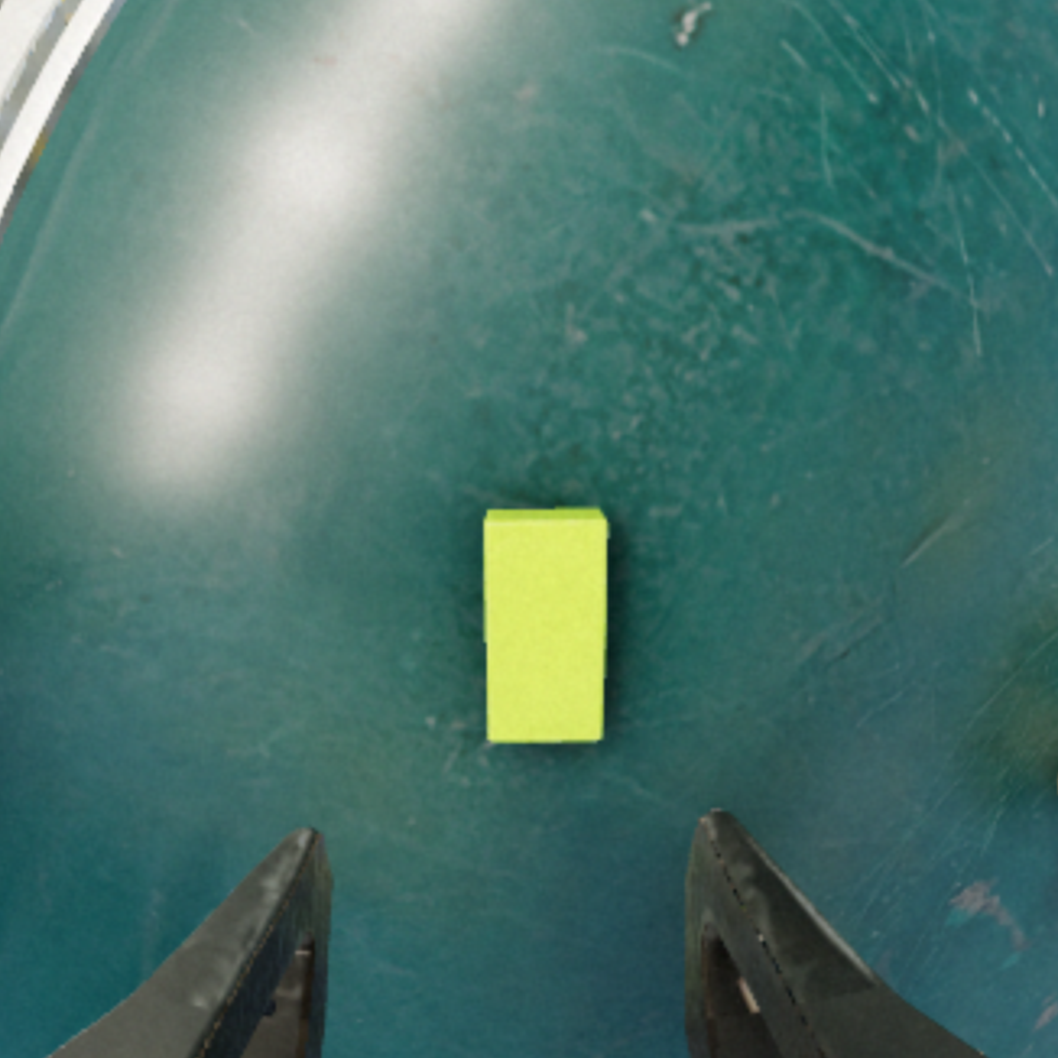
Question: I'm about to grab the green block at [524, 559]. How wide is it? Tell me briefly.
Answer: Approximately 2.4 cm.

Question: What's the depth to the green block at [524, 559]? Tell me briefly.
Answer: 14.7 cm from the camera.

